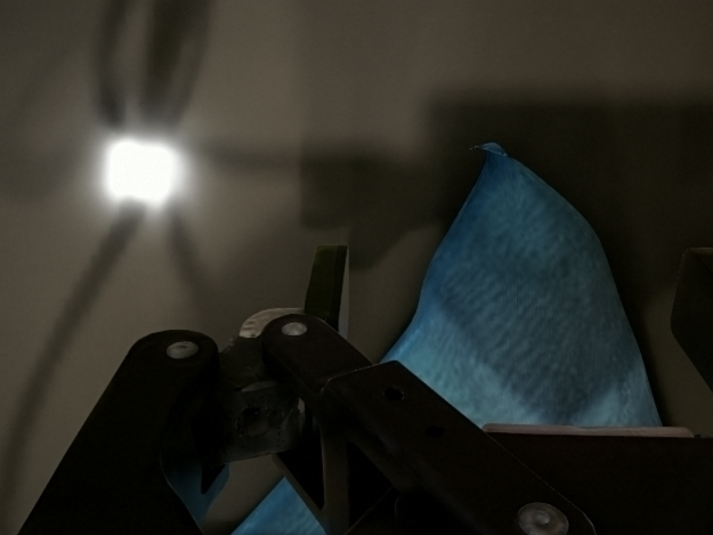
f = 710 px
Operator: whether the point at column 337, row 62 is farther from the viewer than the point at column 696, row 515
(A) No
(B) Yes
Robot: (B) Yes
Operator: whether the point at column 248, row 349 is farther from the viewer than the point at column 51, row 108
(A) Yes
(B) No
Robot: (B) No
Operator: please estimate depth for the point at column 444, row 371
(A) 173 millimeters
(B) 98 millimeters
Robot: (A) 173 millimeters
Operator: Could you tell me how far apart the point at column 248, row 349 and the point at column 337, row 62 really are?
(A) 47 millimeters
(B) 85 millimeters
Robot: (B) 85 millimeters
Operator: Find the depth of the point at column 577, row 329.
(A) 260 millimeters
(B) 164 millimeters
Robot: (B) 164 millimeters
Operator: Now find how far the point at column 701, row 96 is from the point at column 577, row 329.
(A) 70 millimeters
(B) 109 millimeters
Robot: (A) 70 millimeters
